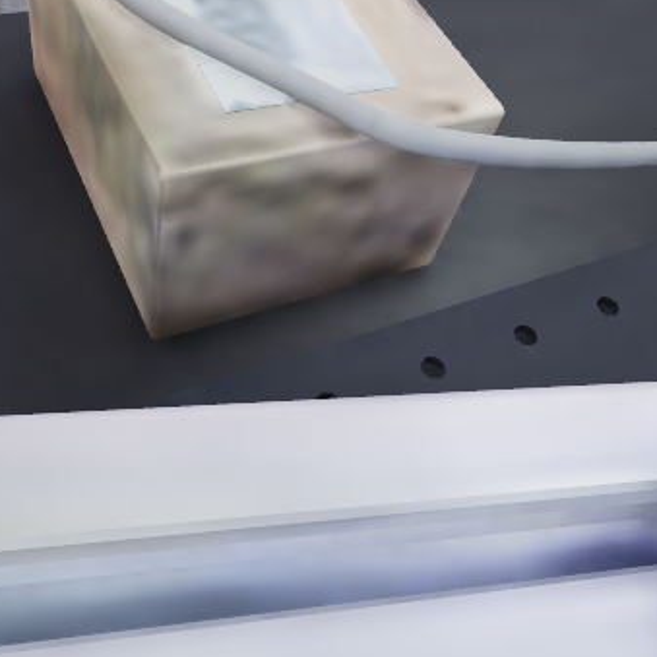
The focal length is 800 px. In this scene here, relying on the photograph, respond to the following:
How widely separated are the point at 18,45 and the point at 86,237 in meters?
0.070

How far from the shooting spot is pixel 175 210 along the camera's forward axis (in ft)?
0.459

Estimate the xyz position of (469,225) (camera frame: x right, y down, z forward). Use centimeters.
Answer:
(3.8, -2.8, 21.4)

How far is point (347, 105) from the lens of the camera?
143mm

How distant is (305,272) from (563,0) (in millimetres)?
181

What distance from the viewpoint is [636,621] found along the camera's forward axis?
9.7 cm

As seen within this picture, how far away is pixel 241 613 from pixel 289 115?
0.289 feet

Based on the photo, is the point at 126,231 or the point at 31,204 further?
the point at 31,204

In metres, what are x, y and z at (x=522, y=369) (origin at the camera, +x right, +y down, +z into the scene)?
(0.042, 0.009, 0.174)

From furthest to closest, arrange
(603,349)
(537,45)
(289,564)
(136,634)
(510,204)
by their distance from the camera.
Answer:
(537,45) > (510,204) > (603,349) > (289,564) > (136,634)

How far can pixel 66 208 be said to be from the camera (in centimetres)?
18.9

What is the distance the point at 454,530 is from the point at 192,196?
0.071 metres

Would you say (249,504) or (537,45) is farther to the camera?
(537,45)

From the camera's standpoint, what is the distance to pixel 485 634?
0.092 m

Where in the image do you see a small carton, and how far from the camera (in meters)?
[250, 206], 0.149 meters

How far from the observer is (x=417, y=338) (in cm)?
17.3

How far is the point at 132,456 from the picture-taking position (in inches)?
3.75

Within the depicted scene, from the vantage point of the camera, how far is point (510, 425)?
0.109 m
